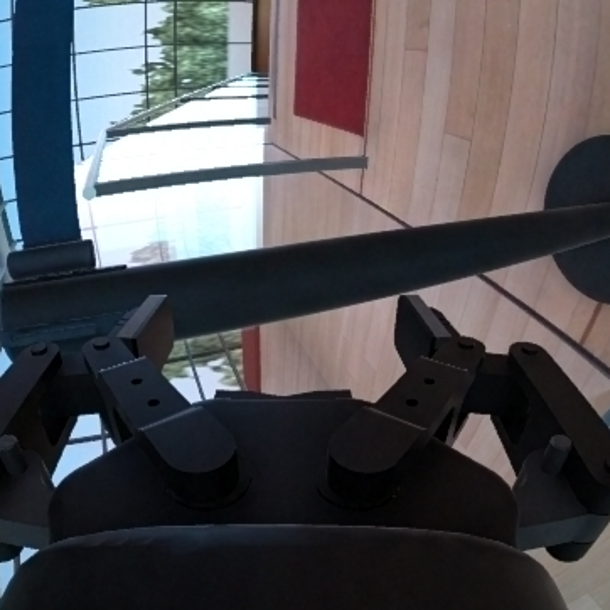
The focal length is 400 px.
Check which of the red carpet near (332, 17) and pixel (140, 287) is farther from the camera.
The red carpet near (332, 17)

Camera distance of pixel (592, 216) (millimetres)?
491 millimetres

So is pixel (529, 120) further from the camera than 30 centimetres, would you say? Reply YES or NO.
YES

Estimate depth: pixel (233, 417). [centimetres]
8.0 centimetres

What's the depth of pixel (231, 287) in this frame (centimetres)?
28.4 centimetres

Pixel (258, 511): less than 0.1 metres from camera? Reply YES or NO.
YES

